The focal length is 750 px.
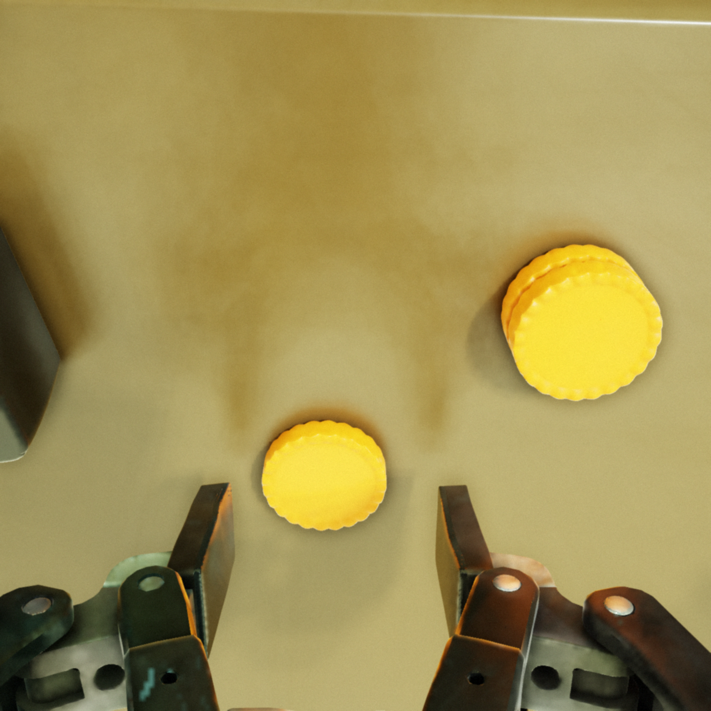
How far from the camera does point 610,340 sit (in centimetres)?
16.3

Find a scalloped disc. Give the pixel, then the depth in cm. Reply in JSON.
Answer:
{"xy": [341, 486], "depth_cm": 19.3}

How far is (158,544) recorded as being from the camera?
212 mm

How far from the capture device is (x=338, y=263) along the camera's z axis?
168mm

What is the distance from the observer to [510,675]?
108mm

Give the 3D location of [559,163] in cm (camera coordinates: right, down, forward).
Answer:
(4.2, -4.0, 15.6)

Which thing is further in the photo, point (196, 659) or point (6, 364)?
point (6, 364)

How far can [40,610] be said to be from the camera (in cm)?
12.8

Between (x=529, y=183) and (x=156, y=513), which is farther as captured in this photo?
(x=156, y=513)

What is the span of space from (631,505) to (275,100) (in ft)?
0.464

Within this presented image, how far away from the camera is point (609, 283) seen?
15.5 cm

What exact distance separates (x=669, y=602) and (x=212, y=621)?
0.476ft

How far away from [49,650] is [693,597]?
0.184 metres

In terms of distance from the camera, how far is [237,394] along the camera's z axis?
0.186 metres

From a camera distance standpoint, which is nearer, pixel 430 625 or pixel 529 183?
pixel 529 183

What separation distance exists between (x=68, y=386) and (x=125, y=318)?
25 millimetres

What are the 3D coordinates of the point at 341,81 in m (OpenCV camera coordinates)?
(-0.003, -0.054, 0.148)

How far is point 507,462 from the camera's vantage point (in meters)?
0.198
